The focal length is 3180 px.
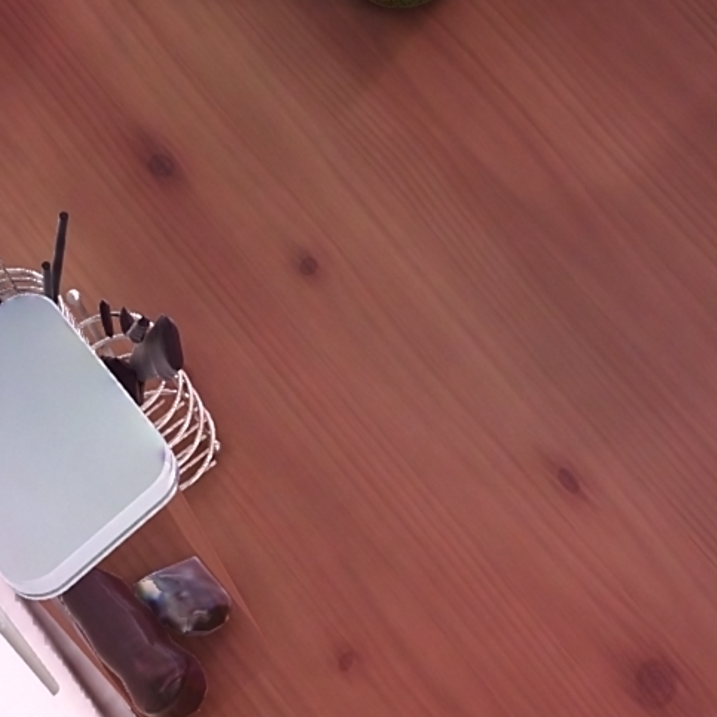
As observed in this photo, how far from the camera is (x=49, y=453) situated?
152.5 cm

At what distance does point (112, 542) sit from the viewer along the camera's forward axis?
1.517 m

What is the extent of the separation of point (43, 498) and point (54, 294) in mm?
198

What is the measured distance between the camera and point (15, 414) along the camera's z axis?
5.045ft

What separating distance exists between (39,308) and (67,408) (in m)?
0.059

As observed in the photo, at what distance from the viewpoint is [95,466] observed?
1517 millimetres

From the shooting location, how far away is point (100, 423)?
5.007 feet

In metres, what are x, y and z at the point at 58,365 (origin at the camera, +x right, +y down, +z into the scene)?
(-0.146, 0.004, 1.545)

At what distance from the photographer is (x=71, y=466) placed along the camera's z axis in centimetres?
151.9

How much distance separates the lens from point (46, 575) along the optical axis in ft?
4.912

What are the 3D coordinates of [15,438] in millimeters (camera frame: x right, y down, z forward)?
(-165, 39, 1532)

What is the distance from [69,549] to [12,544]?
2.9 centimetres

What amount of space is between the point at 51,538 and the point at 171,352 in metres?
0.172

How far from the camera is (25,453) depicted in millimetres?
1527

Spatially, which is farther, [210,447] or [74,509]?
[210,447]

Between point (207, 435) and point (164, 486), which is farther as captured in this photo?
point (207, 435)

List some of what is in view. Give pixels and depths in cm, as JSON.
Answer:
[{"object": "wire utensil holder", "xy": [189, 398], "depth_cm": 175.2}]
